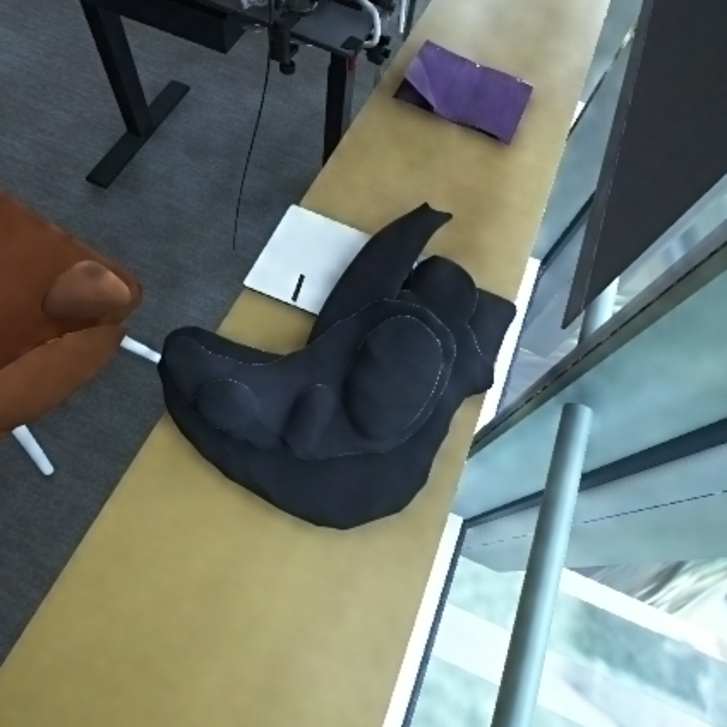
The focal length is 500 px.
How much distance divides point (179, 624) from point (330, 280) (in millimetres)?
569

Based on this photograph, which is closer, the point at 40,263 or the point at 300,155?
the point at 40,263

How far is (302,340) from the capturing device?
2.814 ft

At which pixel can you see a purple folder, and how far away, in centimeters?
(477, 98), 115.0 centimeters

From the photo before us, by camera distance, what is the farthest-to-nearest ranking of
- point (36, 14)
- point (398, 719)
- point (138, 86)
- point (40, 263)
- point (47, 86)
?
point (36, 14)
point (47, 86)
point (138, 86)
point (398, 719)
point (40, 263)

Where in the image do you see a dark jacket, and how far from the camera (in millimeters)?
[338, 439], 686 millimeters

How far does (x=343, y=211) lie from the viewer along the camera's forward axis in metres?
0.978

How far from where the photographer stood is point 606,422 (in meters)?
0.686

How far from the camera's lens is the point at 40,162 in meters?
1.822

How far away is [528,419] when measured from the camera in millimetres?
769

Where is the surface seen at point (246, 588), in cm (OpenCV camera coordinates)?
(-15.9, 30.5, 70.1)

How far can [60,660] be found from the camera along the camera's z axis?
64.7 centimetres

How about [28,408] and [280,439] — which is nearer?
[280,439]

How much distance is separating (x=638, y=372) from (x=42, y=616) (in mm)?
790

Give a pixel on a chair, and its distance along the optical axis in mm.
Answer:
[42, 316], 1122 mm

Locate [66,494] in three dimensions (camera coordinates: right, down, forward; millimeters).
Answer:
(-805, 353, 1402)

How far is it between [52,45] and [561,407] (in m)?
2.500

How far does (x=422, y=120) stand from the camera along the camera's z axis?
1.110m

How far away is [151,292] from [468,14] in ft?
4.157

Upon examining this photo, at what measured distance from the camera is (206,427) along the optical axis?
74.0 centimetres
